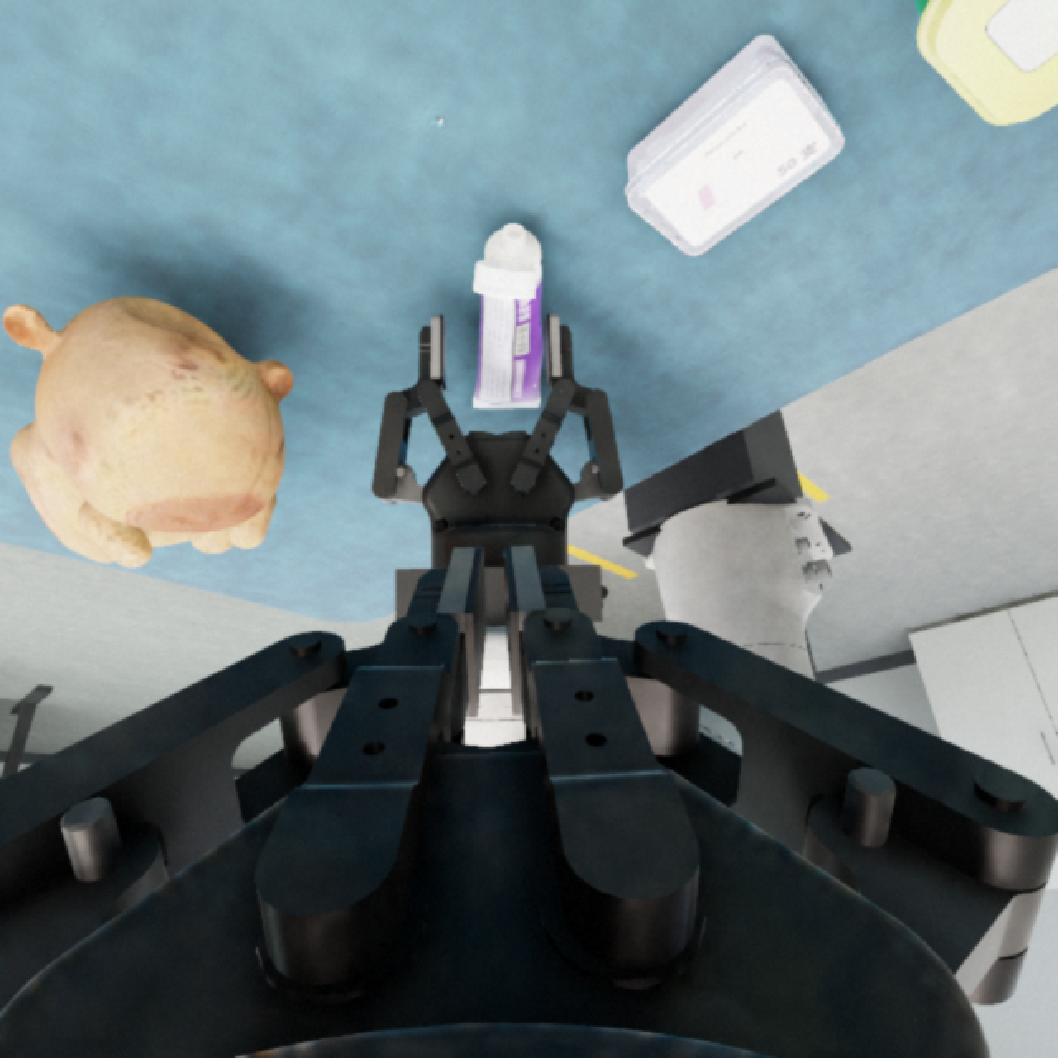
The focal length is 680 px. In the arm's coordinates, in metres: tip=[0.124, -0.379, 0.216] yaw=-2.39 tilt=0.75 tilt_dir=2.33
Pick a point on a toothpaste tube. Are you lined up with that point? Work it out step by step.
Toothpaste tube: pixel (501, 352)
Where the gripper would land if lowered straight down: above the picture
Gap right in the picture ≈ 0.005 m
Gap up in the picture ≈ -0.177 m
Picture right, in the arm's axes = (cos(yaw), sin(yaw)) = (cos(-2.39), sin(-2.39)) = (-0.731, -0.683)
Picture up, in the arm's axes = (-sin(yaw), cos(yaw)) = (0.683, -0.731)
Move = gap right · picture right + gap up · picture up = 0.005 · (-0.731, -0.683) + (-0.177) · (0.683, -0.731) = (-0.125, 0.126) m
New position = tip + move = (0.124, -0.379) + (-0.125, 0.126) = (-0.001, -0.253) m
Distance to move = √((-0.125)² + 0.126²) = 0.177 m
Lined up (within 0.02 m)? 0.177 ≥ 0.02, so no
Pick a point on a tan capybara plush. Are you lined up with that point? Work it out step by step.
Tan capybara plush: pixel (197, 438)
Where the gripper would land if lowered straight down: above the picture
Gap right in the picture ≈ -0.142 m
Gap up in the picture ≈ -0.126 m
Picture right, in the arm's axes = (cos(yaw), sin(yaw)) = (cos(-2.39), sin(-2.39)) = (-0.731, -0.683)
Picture up, in the arm's axes = (-sin(yaw), cos(yaw)) = (0.683, -0.731)
Move = gap right · picture right + gap up · picture up = -0.142 · (-0.731, -0.683) + (-0.126) · (0.683, -0.731) = (0.018, 0.189) m
New position = tip + move = (0.124, -0.379) + (0.018, 0.189) = (0.142, -0.190) m
Distance to move = √(0.018² + 0.189²) = 0.190 m
Lined up (within 0.02 m)? 0.190 ≥ 0.02, so no
